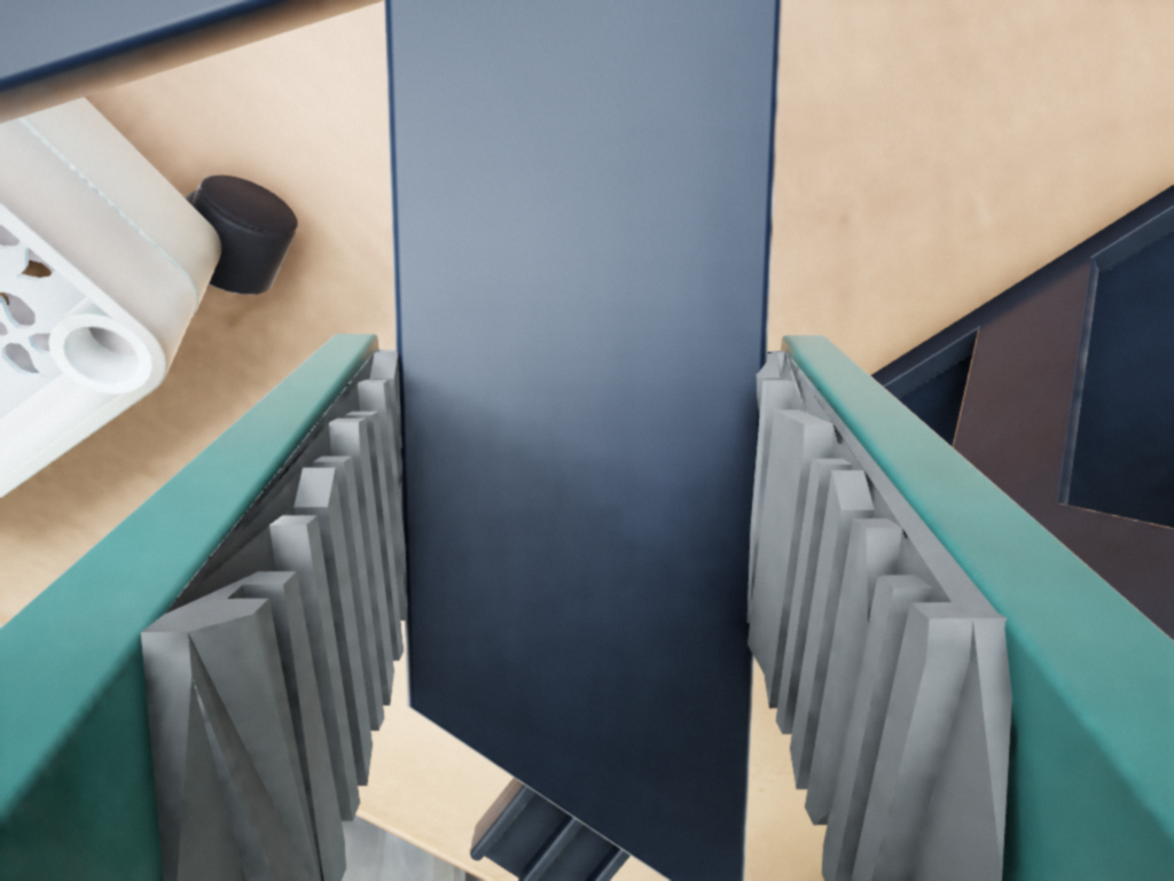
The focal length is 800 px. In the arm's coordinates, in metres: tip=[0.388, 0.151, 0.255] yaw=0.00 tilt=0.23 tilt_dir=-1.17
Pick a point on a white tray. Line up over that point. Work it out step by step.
White tray: pixel (117, 352)
Spot straight below the gripper: (521, 66)
Offset right in the picture ≈ -0.091 m
Offset up in the picture ≈ -0.041 m
Picture right, in the arm's axes = (cos(yaw), sin(yaw)) = (cos(0.00), sin(0.00)) = (1.000, 0.000)
Picture up, in the arm's axes = (-sin(yaw), cos(yaw)) = (0.000, 1.000)
Move = offset right × picture right + offset up × picture up = -0.091 × (1.000, 0.000) + (-0.041) × (0.000, 1.000) = (-0.091, -0.041) m
New position = tip + move = (0.388, 0.151) + (-0.091, -0.041) = (0.297, 0.110) m
Length of the move = √((-0.091)² + (-0.041)²) = 0.100 m
Lined up before moving (within 0.02 m)? 0.100 ≥ 0.02, so no
